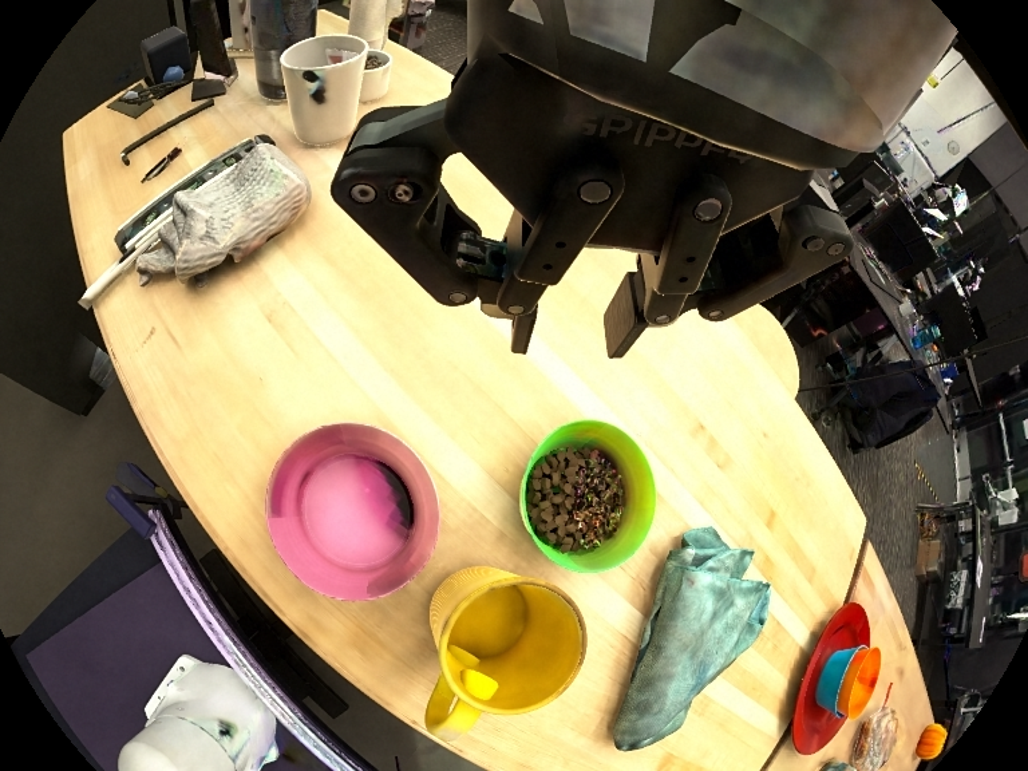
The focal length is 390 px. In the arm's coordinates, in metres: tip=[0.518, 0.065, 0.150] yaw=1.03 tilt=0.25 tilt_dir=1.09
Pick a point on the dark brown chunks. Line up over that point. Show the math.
Dark brown chunks: at (574, 478)
Spot straight below the gripper: (477, 427)
Gap right in the image ≈ 0.079 m
Gap up in the image ≈ -0.042 m
Image right, in the arm's axes = (cos(yaw), sin(yaw)) = (cos(1.03), sin(1.03)) = (0.515, 0.857)
Image up, in the arm's axes = (-sin(yaw), cos(yaw)) = (-0.857, 0.515)
Move = gap right × image right + gap up × image up = 0.079 × (0.515, 0.857) + (-0.042) × (-0.857, 0.515) = (0.077, 0.046) m
New position = tip + move = (0.518, 0.065) + (0.077, 0.046) = (0.595, 0.111) m
Length of the move = √(0.077² + 0.046²) = 0.090 m
Lined up to begin with (within 0.02 m)? 0.090 ≥ 0.02, so no
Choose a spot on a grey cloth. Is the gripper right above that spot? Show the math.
Grey cloth: at (200, 242)
Spot straight below the gripper: (477, 427)
Gap right in the image ≈ -0.268 m
Gap up in the image ≈ 0.118 m
Image right, in the arm's axes = (cos(yaw), sin(yaw)) = (cos(1.03), sin(1.03)) = (0.515, 0.857)
Image up, in the arm's axes = (-sin(yaw), cos(yaw)) = (-0.857, 0.515)
Move = gap right × image right + gap up × image up = -0.268 × (0.515, 0.857) + 0.118 × (-0.857, 0.515) = (-0.239, -0.169) m
New position = tip + move = (0.518, 0.065) + (-0.239, -0.169) = (0.279, -0.104) m
Length of the move = √((-0.239)² + (-0.169)²) = 0.293 m
Lined up (within 0.02 m)? 0.293 ≥ 0.02, so no
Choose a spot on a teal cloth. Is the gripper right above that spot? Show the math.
Teal cloth: at (673, 659)
Spot straight below the gripper: (477, 427)
Gap right in the image ≈ 0.161 m
Gap up in the image ≈ -0.208 m
Image right, in the arm's axes = (cos(yaw), sin(yaw)) = (cos(1.03), sin(1.03)) = (0.515, 0.857)
Image up, in the arm's axes = (-sin(yaw), cos(yaw)) = (-0.857, 0.515)
Move = gap right × image right + gap up × image up = 0.161 × (0.515, 0.857) + (-0.208) × (-0.857, 0.515) = (0.261, 0.031) m
New position = tip + move = (0.518, 0.065) + (0.261, 0.031) = (0.779, 0.096) m
Length of the move = √(0.261² + 0.031²) = 0.263 m
Lined up (within 0.02 m)? 0.263 ≥ 0.02, so no
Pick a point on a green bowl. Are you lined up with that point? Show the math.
Green bowl: at (625, 450)
Spot straight below the gripper: (477, 427)
Gap right in the image ≈ 0.120 m
Gap up in the image ≈ -0.019 m
Image right, in the arm's axes = (cos(yaw), sin(yaw)) = (cos(1.03), sin(1.03)) = (0.515, 0.857)
Image up, in the arm's axes = (-sin(yaw), cos(yaw)) = (-0.857, 0.515)
Move = gap right × image right + gap up × image up = 0.120 × (0.515, 0.857) + (-0.019) × (-0.857, 0.515) = (0.078, 0.093) m
New position = tip + move = (0.518, 0.065) + (0.078, 0.093) = (0.596, 0.158) m
Length of the move = √(0.078² + 0.093²) = 0.121 m
Lined up (within 0.02 m)? 0.121 ≥ 0.02, so no
